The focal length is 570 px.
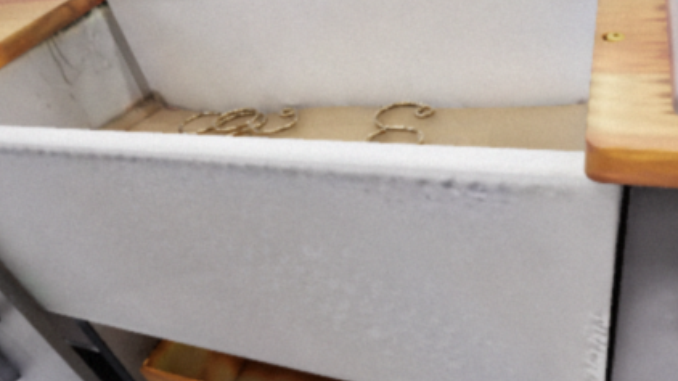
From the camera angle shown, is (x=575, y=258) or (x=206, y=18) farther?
(x=206, y=18)

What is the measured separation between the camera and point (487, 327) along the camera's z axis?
0.23 meters

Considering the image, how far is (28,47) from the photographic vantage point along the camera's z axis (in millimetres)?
354

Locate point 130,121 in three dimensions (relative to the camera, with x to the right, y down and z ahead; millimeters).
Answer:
(-155, -52, 429)

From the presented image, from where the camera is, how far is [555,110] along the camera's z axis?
1.059ft

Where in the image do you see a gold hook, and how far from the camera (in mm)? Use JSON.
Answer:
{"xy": [413, 103], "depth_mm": 362}

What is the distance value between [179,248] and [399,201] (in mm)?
125

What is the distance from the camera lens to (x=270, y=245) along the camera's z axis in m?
0.24

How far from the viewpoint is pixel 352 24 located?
0.34 meters

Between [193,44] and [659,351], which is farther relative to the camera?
[193,44]

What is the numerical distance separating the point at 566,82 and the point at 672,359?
0.16 meters

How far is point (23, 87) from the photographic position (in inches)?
13.96

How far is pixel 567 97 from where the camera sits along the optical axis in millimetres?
324

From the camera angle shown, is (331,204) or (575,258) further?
(331,204)

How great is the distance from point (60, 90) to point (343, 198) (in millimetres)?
262

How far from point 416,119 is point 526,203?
183 mm

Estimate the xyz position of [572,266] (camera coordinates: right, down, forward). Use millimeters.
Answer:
(78, 25, 186)

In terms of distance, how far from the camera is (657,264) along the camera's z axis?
18.6 centimetres
